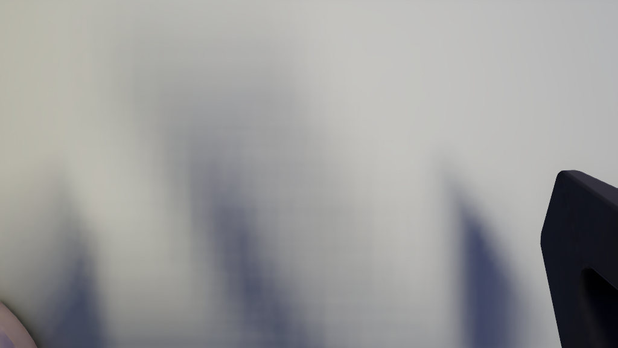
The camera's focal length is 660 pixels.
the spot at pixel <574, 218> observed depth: 9 centimeters
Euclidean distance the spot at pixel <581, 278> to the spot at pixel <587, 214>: 1 centimeter
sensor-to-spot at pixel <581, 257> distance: 9 centimeters
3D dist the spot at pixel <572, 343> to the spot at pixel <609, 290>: 1 centimeter
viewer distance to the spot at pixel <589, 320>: 9 centimeters
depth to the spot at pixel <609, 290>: 9 centimeters
